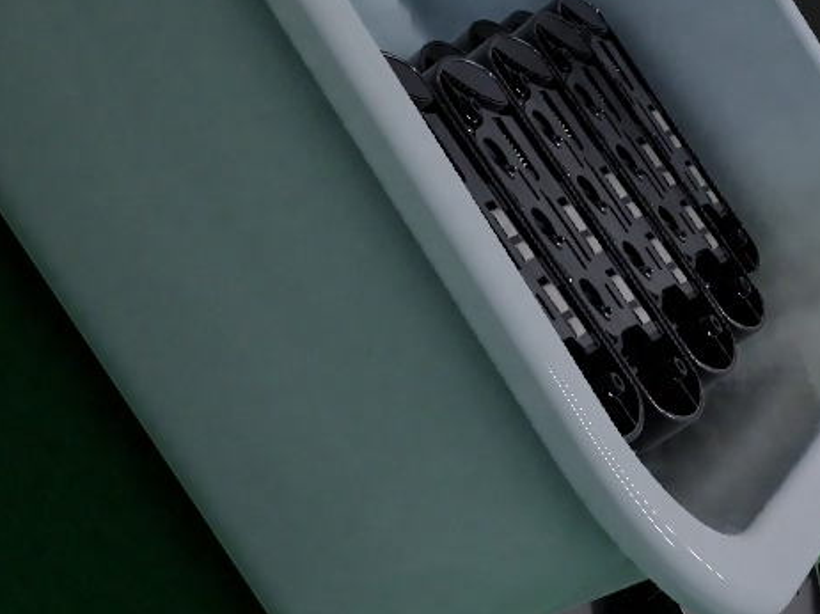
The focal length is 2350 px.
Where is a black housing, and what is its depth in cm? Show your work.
Position in the image: (544, 86)
Opposite edges: (490, 37), (731, 373)
Apparent span = √((731 − 490)² + (373 − 37)²) = 413 px
True span ≈ 8.6 cm
Depth = focal length × true span ÷ apparent span = 2350 × 8.6 ÷ 413 = 48.9 cm
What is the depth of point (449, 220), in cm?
34.9
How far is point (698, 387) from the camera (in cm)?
46.6
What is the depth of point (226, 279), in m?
0.38
